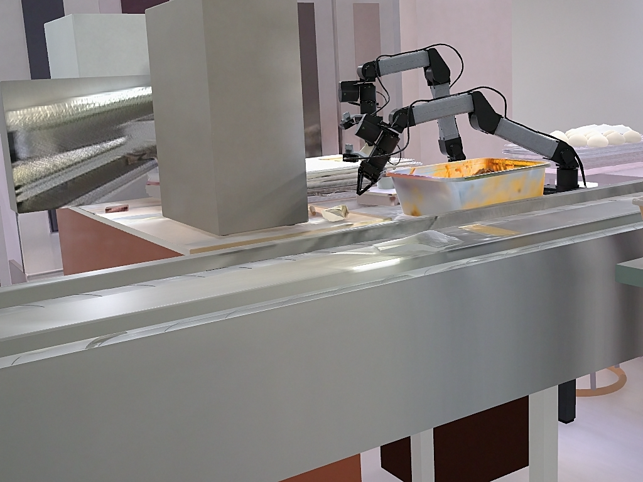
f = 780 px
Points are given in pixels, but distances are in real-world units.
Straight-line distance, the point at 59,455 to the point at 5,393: 11cm.
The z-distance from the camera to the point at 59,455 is 99cm.
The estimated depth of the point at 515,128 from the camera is 230cm.
